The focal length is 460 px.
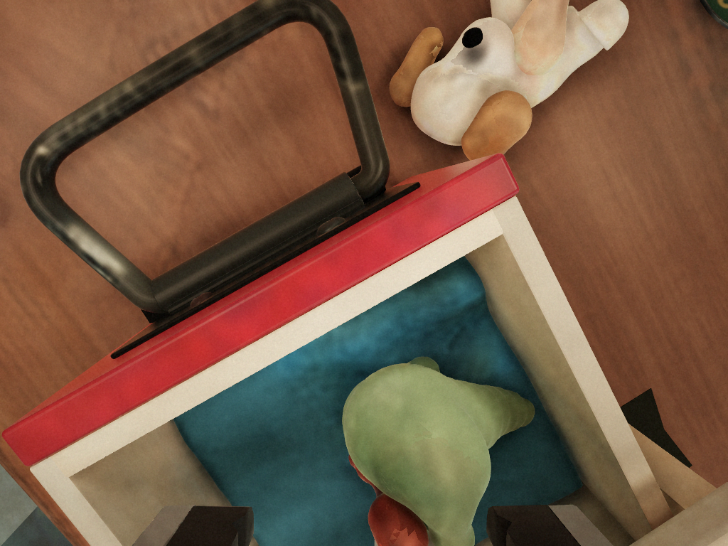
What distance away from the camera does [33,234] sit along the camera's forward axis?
0.165m

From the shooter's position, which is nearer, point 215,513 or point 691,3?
point 215,513

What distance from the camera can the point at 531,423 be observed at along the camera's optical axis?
5.69 inches

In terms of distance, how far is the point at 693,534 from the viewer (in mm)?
93

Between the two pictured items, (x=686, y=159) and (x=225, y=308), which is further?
(x=686, y=159)

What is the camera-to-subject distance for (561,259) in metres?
0.184

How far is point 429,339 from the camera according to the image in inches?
5.64

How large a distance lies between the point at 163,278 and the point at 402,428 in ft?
0.247

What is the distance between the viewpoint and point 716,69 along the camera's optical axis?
0.177 metres

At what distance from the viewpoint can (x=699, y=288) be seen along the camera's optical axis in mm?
191

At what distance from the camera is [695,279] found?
7.49 inches

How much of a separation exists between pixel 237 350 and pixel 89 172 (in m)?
0.112

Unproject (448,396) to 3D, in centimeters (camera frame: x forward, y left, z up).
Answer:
(10.6, -1.9, -2.8)

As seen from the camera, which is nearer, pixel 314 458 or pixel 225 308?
pixel 225 308

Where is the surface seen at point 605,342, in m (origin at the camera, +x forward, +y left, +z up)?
(0.191, -0.099, -0.028)

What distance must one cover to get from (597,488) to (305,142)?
0.147 m

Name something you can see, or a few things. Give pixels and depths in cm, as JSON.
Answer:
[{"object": "open drawer", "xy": [291, 281], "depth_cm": 9.1}, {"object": "green plush toy", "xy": [431, 480], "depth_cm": 9.0}]

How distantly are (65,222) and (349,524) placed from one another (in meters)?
0.121
